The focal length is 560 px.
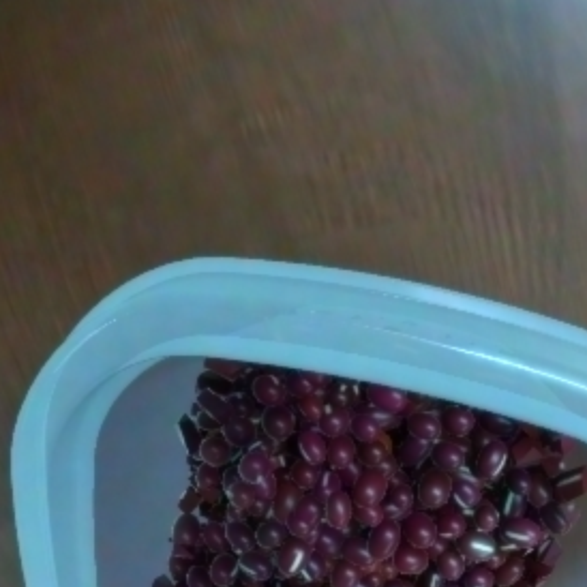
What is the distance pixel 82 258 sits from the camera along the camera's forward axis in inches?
6.15

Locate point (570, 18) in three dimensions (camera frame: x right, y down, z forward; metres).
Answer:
(0.062, -0.068, 0.111)

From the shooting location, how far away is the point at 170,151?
0.469 ft

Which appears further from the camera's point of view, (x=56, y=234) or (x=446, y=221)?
(x=56, y=234)

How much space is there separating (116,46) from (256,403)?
104 millimetres

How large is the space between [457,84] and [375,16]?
0.025m

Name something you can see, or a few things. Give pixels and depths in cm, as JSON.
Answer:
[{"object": "clear plastic container", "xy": [99, 397], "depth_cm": 8.3}]

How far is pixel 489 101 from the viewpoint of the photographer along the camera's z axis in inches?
4.76

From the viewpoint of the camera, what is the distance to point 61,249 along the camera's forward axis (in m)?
0.157

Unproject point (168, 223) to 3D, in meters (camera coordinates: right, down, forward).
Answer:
(-0.033, -0.019, 0.147)

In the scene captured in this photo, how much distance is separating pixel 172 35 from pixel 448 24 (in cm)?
6.8

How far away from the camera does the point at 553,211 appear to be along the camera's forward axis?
12.2cm

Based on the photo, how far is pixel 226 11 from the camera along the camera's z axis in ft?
0.432

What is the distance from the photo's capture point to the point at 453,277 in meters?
0.131

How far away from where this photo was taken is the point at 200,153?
141 millimetres

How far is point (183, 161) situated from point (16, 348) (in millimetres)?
85
